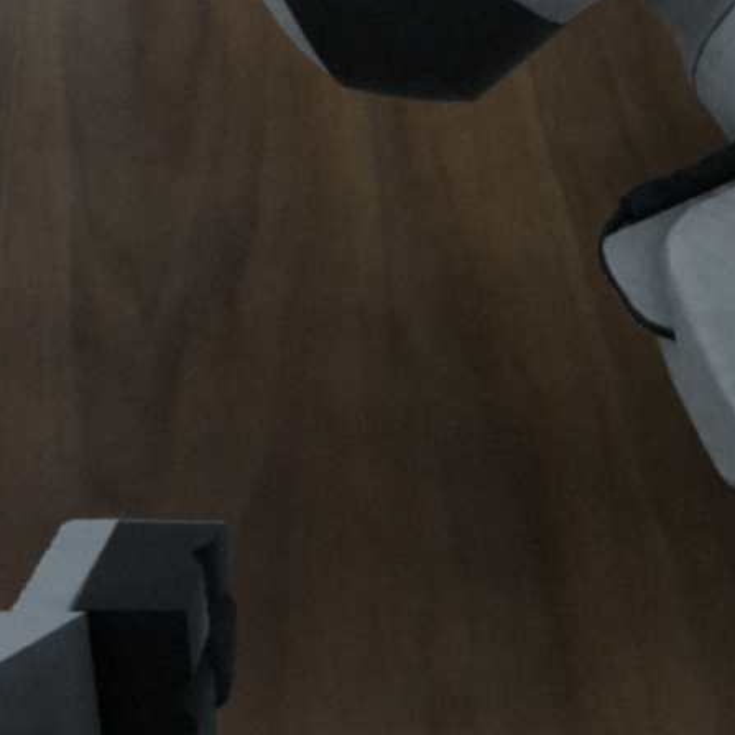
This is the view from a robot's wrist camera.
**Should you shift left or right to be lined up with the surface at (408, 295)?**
Left, judging by the image.

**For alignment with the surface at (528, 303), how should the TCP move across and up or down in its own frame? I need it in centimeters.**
The gripper should go 0.6cm to the left and 10.7cm down.

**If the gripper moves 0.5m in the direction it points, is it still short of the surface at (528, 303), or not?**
No.

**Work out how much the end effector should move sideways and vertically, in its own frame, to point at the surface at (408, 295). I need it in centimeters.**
The alignment correction needed for the surface at (408, 295) in the gripper frame is 4.9cm to the left and 10.5cm down.

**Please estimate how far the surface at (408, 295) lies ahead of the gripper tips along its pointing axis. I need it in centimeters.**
Approx. 34.4cm.

